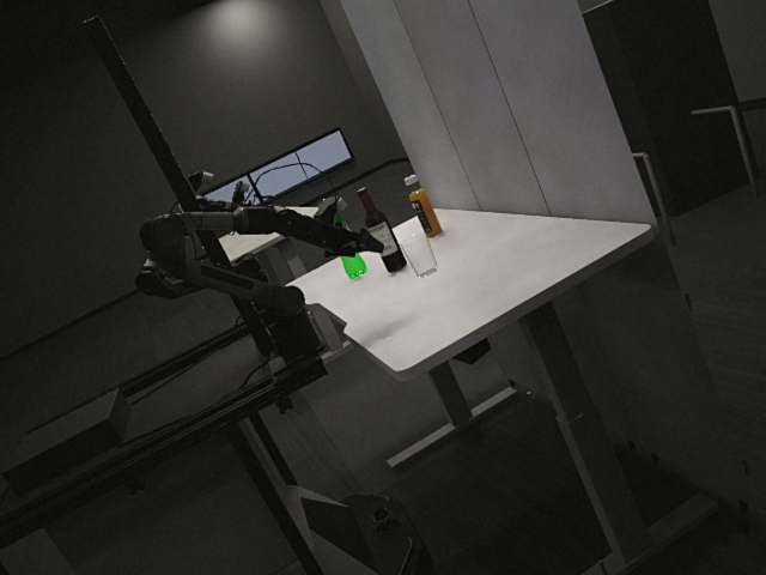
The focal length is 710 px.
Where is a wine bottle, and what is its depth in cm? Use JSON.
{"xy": [372, 221], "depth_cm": 191.4}
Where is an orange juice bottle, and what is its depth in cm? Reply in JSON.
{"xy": [425, 218], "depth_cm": 211.0}
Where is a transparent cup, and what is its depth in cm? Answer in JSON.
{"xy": [424, 261], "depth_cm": 176.1}
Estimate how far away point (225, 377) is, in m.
1.775
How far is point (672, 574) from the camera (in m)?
1.578
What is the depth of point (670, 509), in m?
1.759
